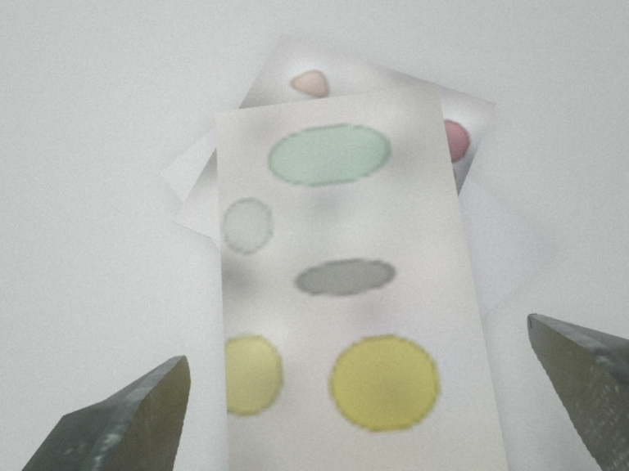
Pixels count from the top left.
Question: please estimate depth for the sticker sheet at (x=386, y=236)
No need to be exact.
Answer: Around 0.17 metres.

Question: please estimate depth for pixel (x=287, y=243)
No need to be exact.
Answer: Around 0.18 metres.

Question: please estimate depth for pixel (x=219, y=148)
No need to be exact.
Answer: Around 0.19 metres.

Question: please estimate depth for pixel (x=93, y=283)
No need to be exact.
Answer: Around 0.18 metres.

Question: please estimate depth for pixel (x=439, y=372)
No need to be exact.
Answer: Around 0.16 metres.

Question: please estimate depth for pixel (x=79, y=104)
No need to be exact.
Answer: Around 0.21 metres.

